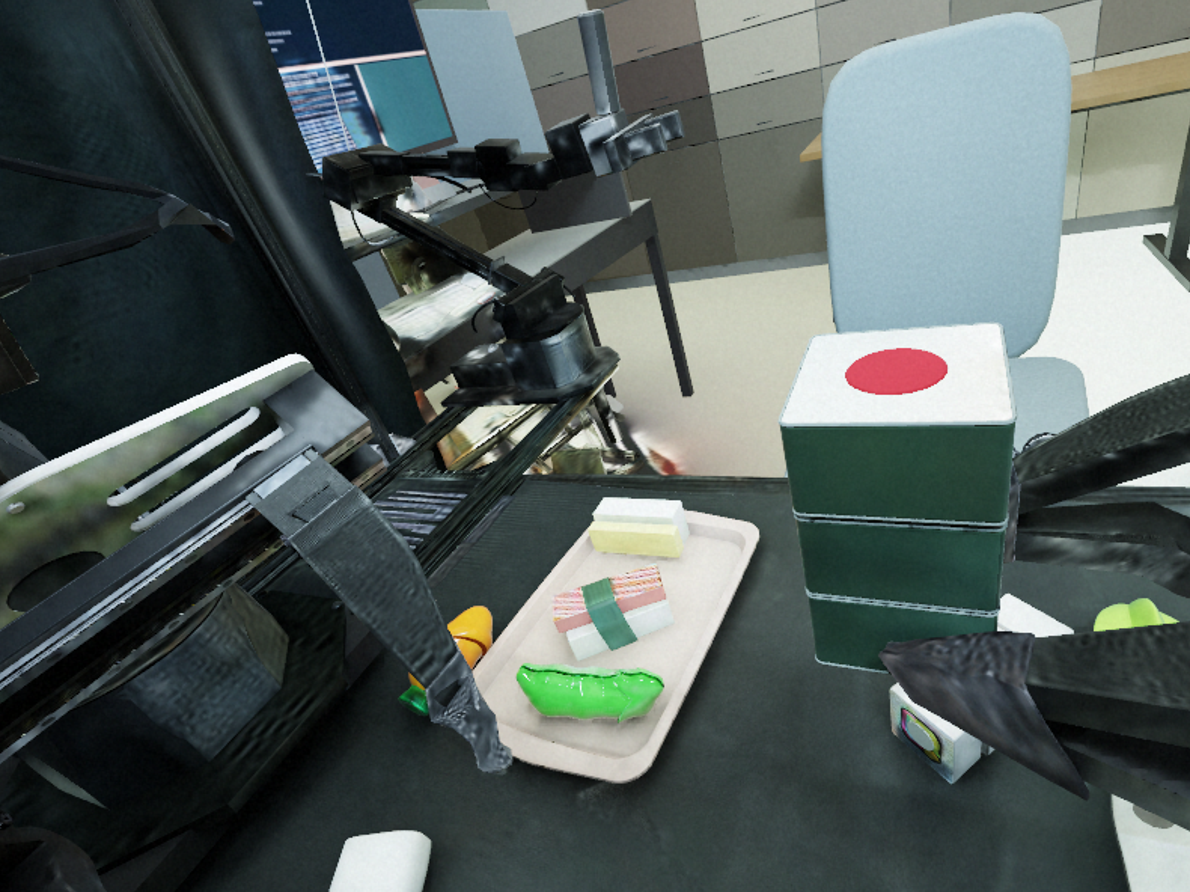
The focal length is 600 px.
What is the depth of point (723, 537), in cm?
47.7
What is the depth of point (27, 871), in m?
0.137
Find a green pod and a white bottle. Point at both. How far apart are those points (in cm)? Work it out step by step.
Green pod: pixel (594, 698), depth ~ 35.1 cm
White bottle: pixel (393, 859), depth ~ 29.3 cm
Difference in the image plane ~ 10.5 cm
Depth difference = 35.1 - 29.3 = 5.8 cm
Distance = sqrt(difference in the image plane**2 + depth difference**2) = sqrt(10.5**2 + 5.8**2) = 12.0 cm
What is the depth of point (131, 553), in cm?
13.9
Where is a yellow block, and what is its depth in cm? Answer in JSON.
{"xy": [636, 544], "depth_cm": 47.4}
